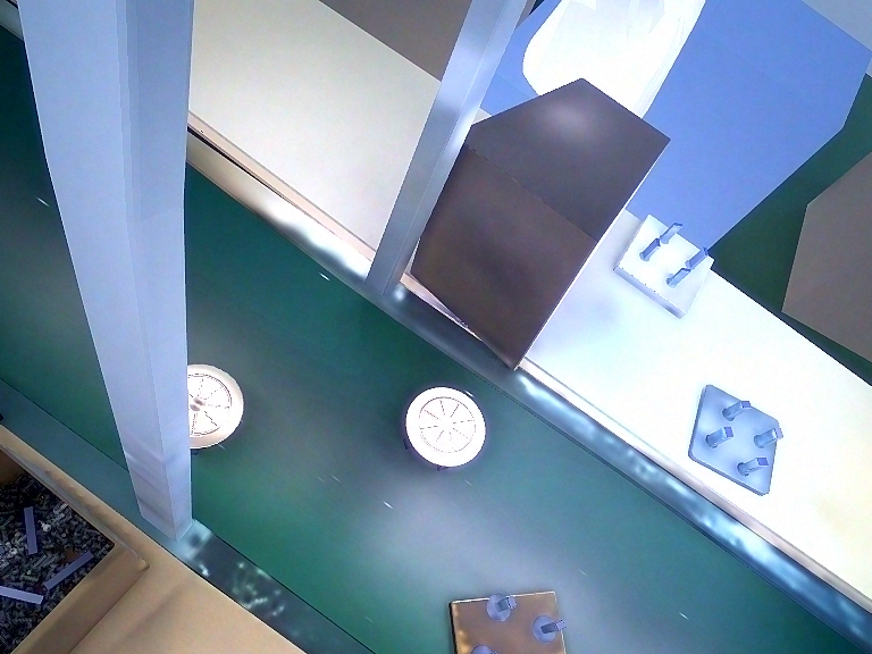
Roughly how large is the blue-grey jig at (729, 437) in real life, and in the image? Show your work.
Physical size ≈ 13.9 cm
Edges: (695, 422), (774, 457)
Size in pixels = √((774 - 695)² + (457 - 422)²) = 86 px
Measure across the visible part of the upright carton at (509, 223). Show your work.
Physical size ≈ 36.9 cm
Edges: (450, 311), (600, 89)
Size in pixels = √((600 - 450)² + (311 - 89)²) = 268 px
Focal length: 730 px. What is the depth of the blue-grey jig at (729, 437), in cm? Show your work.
Distance = focal length × physical size / size in pixels = 730 × 13.9 / 86 = 118.0 cm
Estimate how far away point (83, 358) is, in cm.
92.5
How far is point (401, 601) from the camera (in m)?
0.901
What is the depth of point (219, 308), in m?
1.009
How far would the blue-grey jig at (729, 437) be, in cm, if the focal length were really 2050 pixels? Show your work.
Distance = focal length × physical size / size in pixels = 2050 × 13.9 / 86 = 331.3 cm
